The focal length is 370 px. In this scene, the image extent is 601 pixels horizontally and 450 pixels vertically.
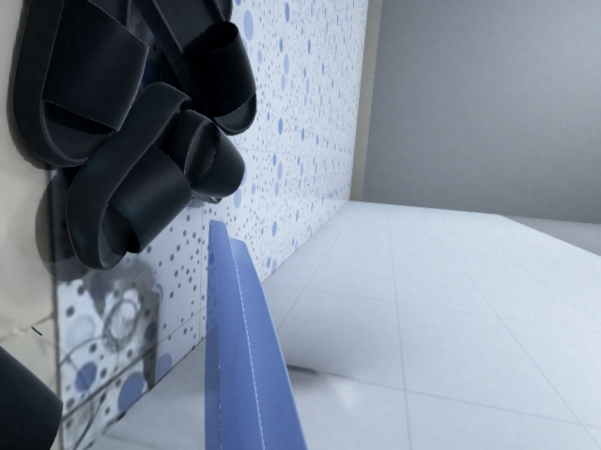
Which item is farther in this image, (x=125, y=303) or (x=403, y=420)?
(x=403, y=420)

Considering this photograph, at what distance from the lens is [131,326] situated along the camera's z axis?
48.3cm

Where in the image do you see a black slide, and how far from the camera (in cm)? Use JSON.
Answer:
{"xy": [68, 68], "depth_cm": 29.4}

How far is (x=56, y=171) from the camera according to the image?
1.138 ft

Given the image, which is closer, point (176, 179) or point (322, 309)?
point (176, 179)

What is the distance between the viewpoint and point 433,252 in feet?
5.262

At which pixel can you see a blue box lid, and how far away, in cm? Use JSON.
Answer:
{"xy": [254, 412], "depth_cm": 7.9}

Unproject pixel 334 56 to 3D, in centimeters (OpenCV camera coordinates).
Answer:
(17.3, -85.0, 184.5)

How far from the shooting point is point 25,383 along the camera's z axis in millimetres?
257

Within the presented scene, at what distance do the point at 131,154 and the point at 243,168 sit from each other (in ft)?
0.590

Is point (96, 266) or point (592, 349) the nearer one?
point (96, 266)

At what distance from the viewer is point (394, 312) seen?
35.62 inches

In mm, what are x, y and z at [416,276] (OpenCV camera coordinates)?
(390, 172, 1230)

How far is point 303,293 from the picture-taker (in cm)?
98.7

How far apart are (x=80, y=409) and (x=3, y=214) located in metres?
0.241

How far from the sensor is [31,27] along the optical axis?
0.973 feet

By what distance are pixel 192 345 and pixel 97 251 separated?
371 mm

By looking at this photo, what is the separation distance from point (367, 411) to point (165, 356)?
0.319 metres

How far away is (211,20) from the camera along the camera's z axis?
455mm
